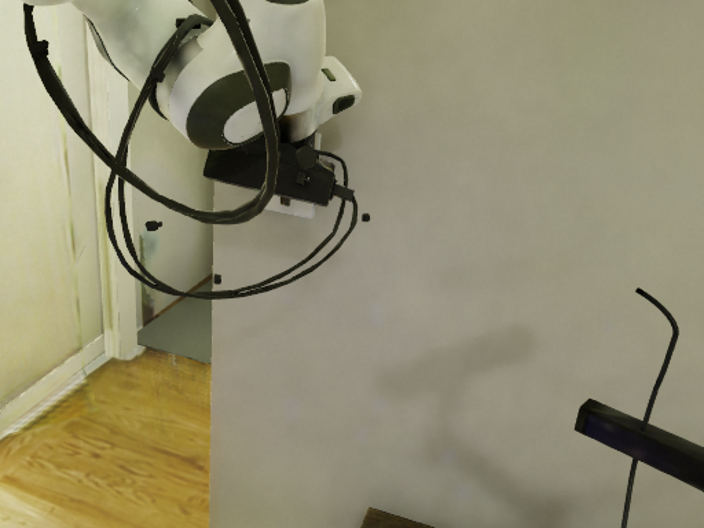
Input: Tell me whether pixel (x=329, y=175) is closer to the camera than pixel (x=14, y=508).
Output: Yes.
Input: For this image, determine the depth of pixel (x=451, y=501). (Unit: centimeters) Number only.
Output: 98.5
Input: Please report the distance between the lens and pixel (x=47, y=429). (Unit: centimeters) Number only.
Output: 224.1
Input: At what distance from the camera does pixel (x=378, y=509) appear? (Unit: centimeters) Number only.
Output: 103.6
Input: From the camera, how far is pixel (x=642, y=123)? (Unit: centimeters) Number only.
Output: 71.7
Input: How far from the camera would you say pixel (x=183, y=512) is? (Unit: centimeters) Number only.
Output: 194.6
